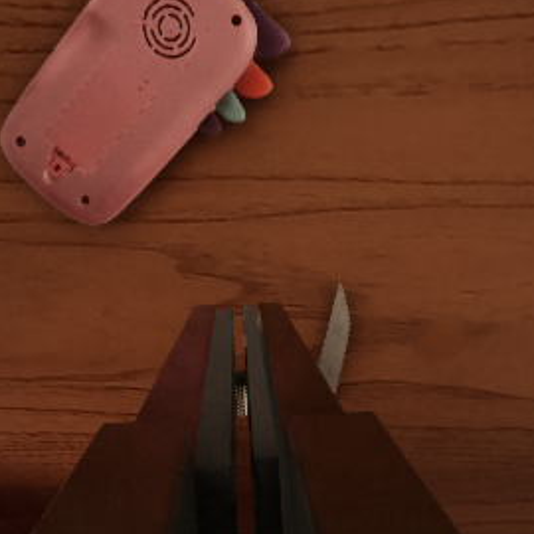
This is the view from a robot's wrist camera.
How far would I have to move to get from the black handled knife located at (335, 333) to the pink battery cover located at (109, 101) in a straight line, in inches? Return JSON.
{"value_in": 6.7}
The pink toy phone located at (226, 28) is how far from the camera, in inches? Return JSON.
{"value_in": 6.7}
how long is the thing, the pink battery cover located at (109, 101)
Measure in inches. Return JSON.
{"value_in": 2.6}
